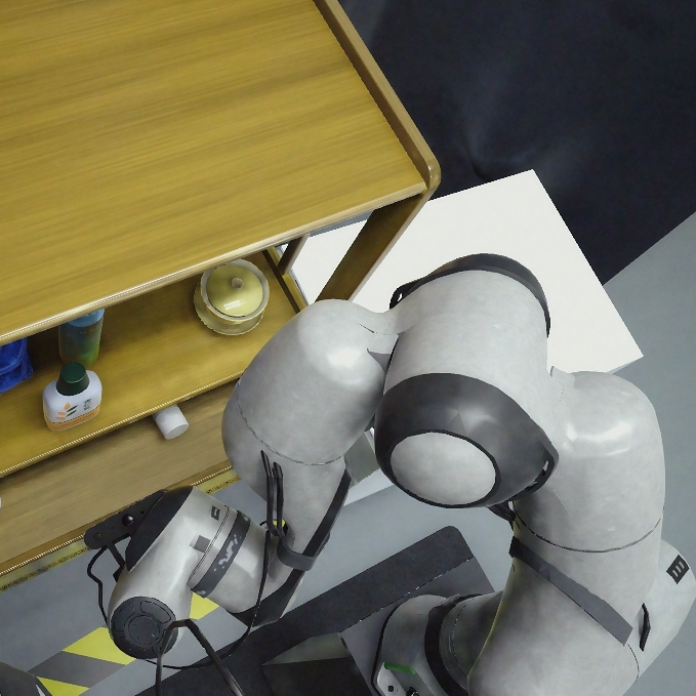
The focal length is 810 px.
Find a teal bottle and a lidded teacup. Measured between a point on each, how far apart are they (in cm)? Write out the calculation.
Teal bottle: at (88, 341), depth: about 103.5 cm
Lidded teacup: at (258, 273), depth: about 114.9 cm
Gap across the image: about 24.4 cm
Depth gap = 114.9 - 103.5 = 11.4 cm
Straight-line distance = sqrt(gap across the image^2 + depth gap^2) = sqrt(24.4^2 + 11.4^2) = 26.9 cm
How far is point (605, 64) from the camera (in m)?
1.686
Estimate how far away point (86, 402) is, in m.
1.017
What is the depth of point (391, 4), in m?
1.849
